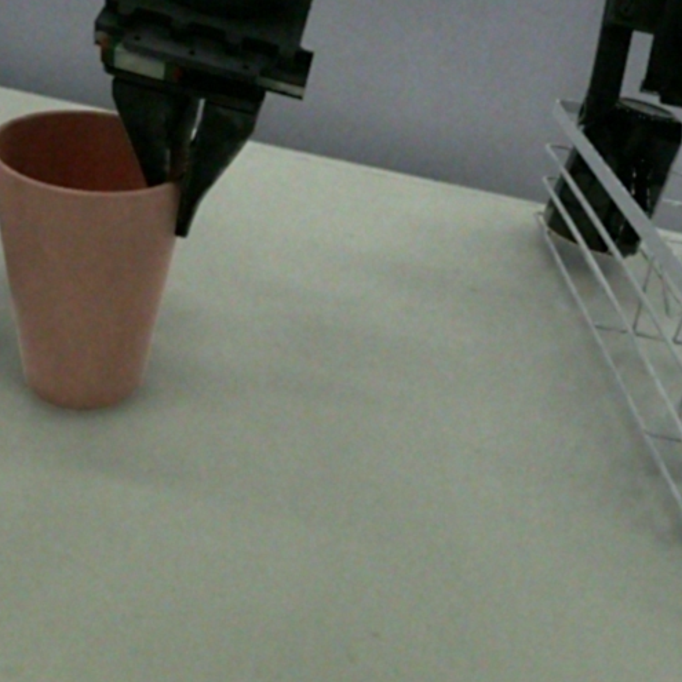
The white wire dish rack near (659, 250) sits 16.0 inches from the camera.
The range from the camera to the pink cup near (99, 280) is 12.3 inches.
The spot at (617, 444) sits 17.7 inches from the camera.
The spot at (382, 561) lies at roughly 13.3 inches from the camera.
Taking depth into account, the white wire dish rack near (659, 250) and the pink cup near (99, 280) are 11.5 inches apart.
